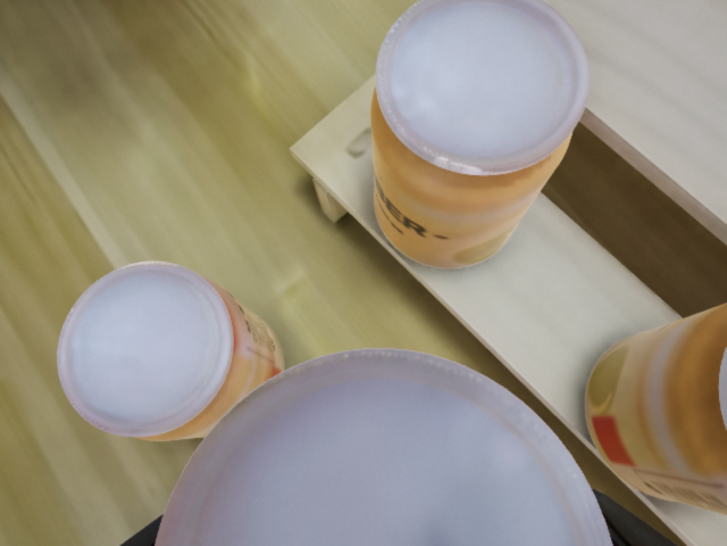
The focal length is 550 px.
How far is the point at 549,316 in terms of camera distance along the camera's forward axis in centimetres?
22.9

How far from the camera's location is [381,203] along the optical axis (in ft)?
0.699

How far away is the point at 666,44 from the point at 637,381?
0.117 meters

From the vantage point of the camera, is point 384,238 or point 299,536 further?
point 384,238

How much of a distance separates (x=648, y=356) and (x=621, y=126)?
7.6 cm

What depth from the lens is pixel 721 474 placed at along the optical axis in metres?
0.139

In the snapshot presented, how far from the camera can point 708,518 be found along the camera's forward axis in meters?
0.207

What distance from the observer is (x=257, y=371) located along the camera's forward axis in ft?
0.718

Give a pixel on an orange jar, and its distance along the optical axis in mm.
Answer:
(481, 106), 154 mm

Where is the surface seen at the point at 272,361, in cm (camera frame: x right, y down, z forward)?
(-4.1, 3.9, 24.6)

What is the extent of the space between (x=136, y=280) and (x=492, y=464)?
6.19 inches

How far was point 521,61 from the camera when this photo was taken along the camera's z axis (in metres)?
0.157

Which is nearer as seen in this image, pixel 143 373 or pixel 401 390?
pixel 401 390

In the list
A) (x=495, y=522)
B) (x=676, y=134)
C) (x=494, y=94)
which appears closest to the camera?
(x=495, y=522)

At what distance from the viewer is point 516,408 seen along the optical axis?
7.4 cm

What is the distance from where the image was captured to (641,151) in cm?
18.2

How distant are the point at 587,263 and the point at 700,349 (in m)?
0.091

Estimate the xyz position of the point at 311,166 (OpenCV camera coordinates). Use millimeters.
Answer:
(-24, -48, 251)
